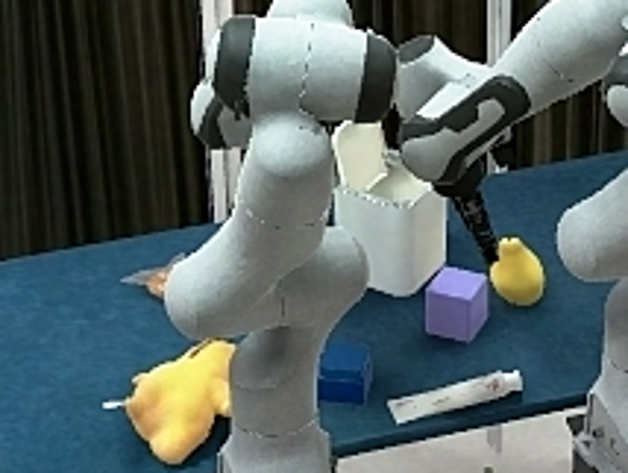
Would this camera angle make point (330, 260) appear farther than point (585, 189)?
No

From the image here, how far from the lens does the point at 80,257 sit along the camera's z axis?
3464mm

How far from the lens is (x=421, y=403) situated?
309.7 centimetres

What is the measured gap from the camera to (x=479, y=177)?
9.973 feet

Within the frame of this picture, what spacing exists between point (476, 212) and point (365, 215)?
30.3 cm

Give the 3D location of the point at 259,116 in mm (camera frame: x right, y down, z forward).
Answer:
(-61, -135, 2537)

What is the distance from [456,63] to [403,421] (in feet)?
1.67

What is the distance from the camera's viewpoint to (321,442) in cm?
288.1

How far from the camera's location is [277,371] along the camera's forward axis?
278.7 centimetres

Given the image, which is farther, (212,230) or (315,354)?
(212,230)

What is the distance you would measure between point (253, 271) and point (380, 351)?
1.988 feet

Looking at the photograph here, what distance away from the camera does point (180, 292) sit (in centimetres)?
270.8

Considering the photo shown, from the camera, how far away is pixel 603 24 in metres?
2.59

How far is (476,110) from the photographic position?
2756 millimetres

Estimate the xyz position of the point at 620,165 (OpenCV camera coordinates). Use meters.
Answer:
(0.500, -0.115, 3.652)

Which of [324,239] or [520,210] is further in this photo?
[520,210]

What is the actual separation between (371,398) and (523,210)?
55.1 cm

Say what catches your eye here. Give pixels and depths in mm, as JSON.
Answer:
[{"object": "yellow plush toy", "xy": [159, 398], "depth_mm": 3002}, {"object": "yellow fruit", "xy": [515, 283], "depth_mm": 3280}, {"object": "blue block", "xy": [344, 368], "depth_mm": 3098}, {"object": "purple cube block", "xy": [453, 298], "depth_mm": 3206}, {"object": "white toothpaste tube", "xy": [450, 401], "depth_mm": 3092}]
